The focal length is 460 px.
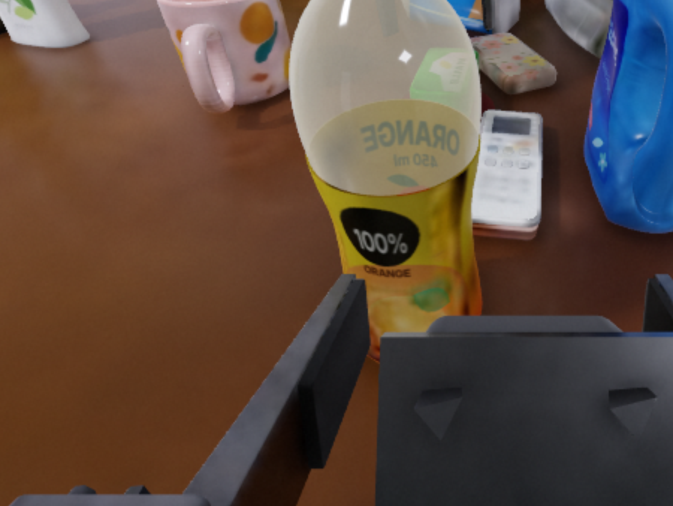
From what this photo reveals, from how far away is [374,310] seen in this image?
8.25 inches

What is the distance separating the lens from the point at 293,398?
0.108 meters

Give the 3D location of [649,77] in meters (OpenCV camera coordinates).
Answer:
(0.183, -0.101, 0.214)

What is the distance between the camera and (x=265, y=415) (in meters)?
0.102

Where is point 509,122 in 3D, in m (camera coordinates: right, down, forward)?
(0.141, -0.106, 0.338)

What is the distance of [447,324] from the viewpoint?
0.177 feet

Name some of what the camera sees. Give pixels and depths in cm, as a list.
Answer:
- pink mug (234, 36): 41.3 cm

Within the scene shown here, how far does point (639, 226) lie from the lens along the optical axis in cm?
24.8

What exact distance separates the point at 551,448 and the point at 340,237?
0.157 m

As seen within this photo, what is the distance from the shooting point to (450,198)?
6.31 inches

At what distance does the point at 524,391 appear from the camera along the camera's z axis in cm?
4.0

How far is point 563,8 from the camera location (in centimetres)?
45.9
